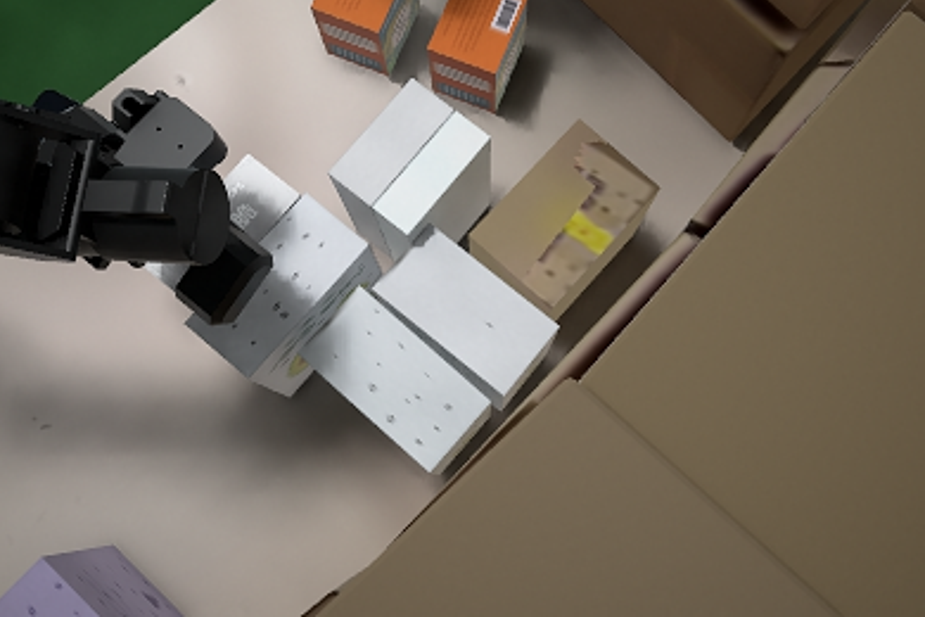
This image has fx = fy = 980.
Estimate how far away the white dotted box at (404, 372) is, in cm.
72.4
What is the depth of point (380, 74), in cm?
98.2
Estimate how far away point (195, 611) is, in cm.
85.1
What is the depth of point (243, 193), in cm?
78.9
